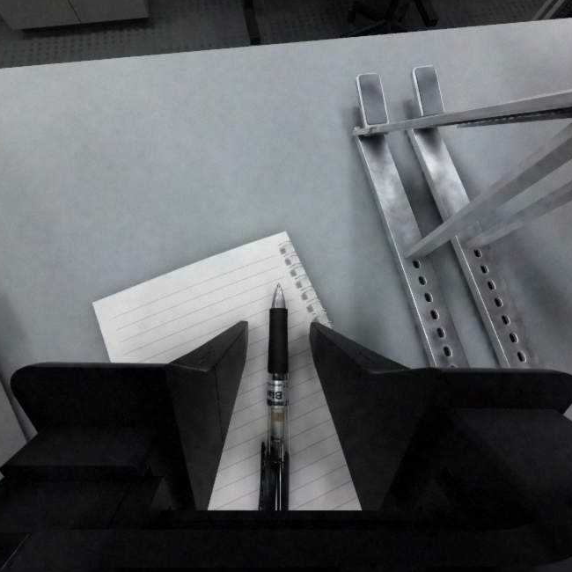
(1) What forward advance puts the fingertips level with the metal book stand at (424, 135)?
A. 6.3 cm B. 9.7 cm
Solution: B
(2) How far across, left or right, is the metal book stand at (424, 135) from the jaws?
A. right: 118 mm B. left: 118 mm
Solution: A
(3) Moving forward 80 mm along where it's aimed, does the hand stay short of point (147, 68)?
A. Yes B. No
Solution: A
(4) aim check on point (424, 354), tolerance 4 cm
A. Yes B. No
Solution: B
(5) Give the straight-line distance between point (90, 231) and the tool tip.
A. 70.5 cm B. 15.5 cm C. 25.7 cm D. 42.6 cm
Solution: B
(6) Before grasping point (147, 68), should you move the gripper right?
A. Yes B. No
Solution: B
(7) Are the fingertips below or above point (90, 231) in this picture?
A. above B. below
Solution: B
